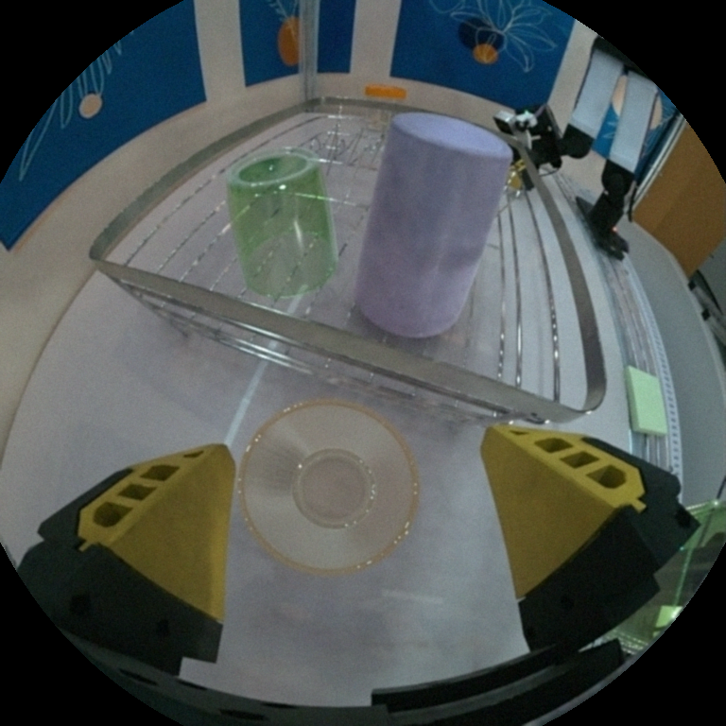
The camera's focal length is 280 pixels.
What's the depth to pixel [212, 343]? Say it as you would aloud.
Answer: Twenty-one centimetres.
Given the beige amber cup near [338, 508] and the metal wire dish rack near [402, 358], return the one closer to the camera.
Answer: The metal wire dish rack.
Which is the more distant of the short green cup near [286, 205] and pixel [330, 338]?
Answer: The short green cup near [286, 205].
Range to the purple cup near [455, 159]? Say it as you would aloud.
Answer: Nine centimetres.
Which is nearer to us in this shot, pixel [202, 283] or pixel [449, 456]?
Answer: Pixel [449, 456].
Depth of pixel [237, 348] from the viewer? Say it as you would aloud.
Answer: Eighteen centimetres.
